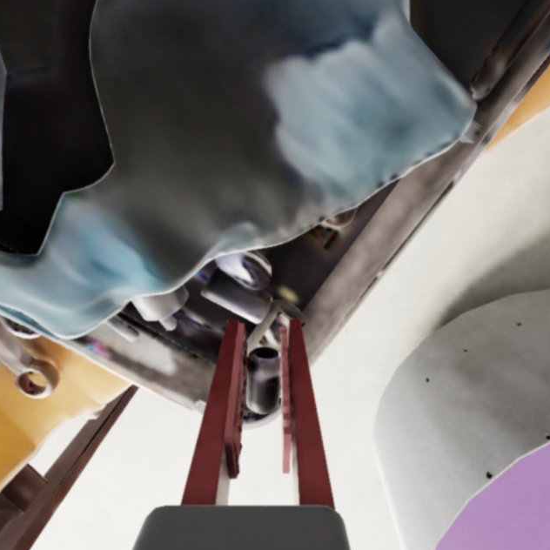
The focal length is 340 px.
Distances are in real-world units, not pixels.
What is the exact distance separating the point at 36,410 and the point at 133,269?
0.185 meters

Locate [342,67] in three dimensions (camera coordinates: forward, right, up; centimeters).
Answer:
(13.0, 2.6, 7.9)

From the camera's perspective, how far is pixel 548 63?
0.137m

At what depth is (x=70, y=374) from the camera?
23.2 cm

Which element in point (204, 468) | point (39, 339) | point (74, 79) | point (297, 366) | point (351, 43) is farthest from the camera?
point (39, 339)

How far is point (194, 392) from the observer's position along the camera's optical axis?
0.206 meters

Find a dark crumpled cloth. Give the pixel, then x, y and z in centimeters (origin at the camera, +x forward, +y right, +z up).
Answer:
(211, 82), at (15.1, -2.8, 8.5)

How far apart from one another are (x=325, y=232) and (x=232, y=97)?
0.080 m

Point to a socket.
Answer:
(264, 364)

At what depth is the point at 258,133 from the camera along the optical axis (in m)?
0.151

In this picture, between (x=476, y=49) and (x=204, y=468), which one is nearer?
(x=204, y=468)

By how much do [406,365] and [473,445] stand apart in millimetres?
194

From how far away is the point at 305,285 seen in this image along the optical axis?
0.195m

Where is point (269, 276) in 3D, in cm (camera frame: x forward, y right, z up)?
(17.2, -0.3, -0.1)

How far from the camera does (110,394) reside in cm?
23.4

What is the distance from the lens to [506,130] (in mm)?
175

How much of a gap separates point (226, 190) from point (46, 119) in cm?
10.9

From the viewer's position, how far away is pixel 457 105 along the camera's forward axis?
12.0 centimetres

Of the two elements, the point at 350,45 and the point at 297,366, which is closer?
the point at 297,366
